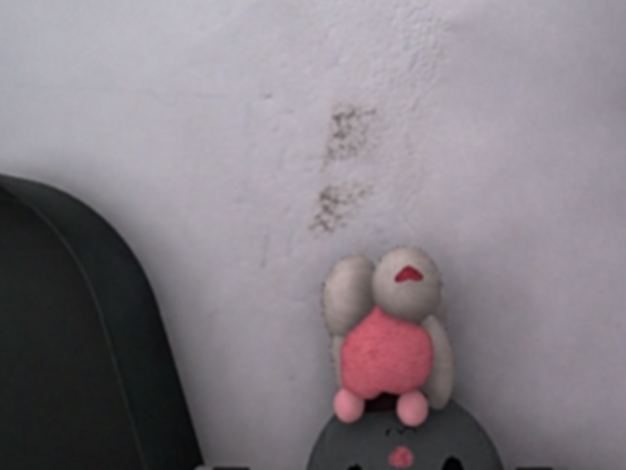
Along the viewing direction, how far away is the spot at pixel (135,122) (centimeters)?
19.8
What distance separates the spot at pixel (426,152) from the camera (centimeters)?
16.7
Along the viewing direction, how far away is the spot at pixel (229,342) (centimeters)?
18.3
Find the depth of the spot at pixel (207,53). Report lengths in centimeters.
19.1
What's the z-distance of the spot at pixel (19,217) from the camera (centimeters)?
20.6
